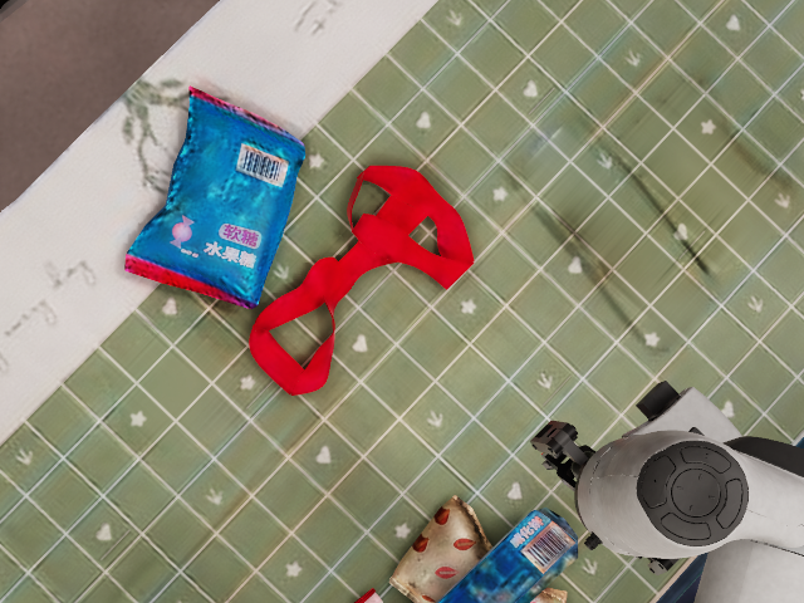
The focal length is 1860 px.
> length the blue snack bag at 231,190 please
Looks like 0.18 m.
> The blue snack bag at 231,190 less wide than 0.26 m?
yes
